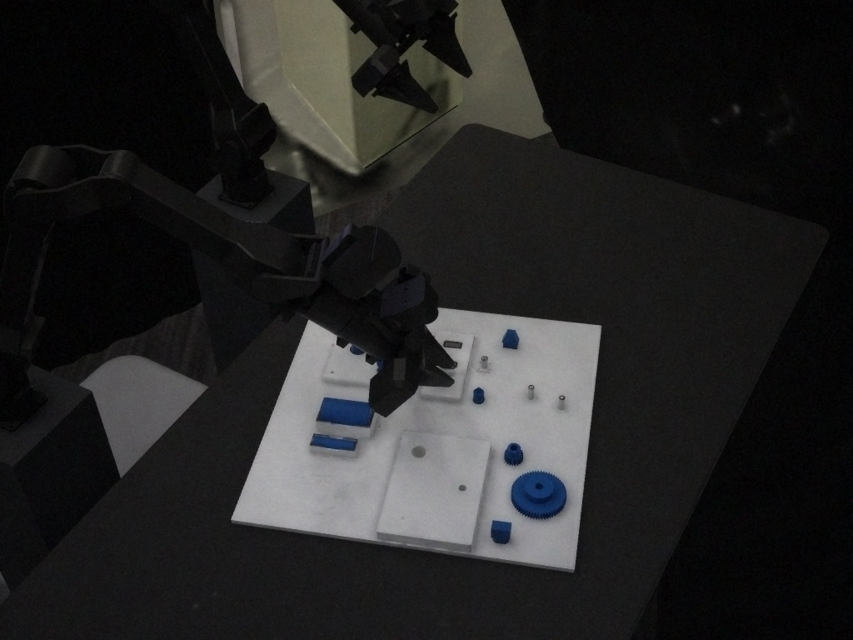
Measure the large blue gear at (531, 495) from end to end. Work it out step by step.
True span ≈ 6.2 cm
Endpoints: (510, 495), (566, 495)
Span in pixels = 566 - 510 = 56 px
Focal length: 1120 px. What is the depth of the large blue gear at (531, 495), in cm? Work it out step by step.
Depth = focal length * true span / span in pixels = 1120 * 6.2 / 56 = 124.0 cm
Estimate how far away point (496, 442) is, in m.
1.329
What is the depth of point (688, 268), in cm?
156.0
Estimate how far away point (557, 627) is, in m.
1.153
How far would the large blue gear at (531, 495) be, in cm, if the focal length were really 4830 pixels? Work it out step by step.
Depth = focal length * true span / span in pixels = 4830 * 6.2 / 56 = 534.8 cm
